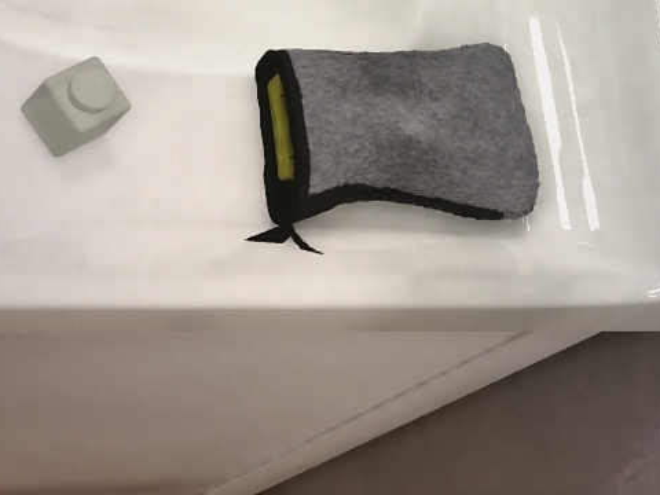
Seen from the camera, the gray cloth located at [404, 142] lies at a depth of 0.99 m.
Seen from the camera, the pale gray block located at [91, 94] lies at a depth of 0.90 m.
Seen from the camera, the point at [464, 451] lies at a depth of 1.30 m.
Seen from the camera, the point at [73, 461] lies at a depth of 1.32 m.
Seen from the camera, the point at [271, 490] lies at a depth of 1.60 m.
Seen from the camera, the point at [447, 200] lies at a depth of 1.00 m.
